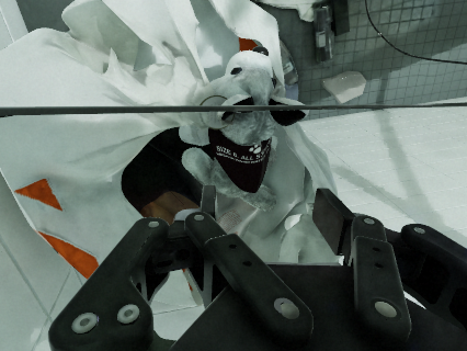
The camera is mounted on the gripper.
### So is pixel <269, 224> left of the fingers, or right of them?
Right.

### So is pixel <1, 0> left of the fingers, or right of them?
Left.

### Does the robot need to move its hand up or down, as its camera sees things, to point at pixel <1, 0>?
Up.

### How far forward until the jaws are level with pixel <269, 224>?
13.2 centimetres.

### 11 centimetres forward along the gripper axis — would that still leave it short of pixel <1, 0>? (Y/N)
Y.

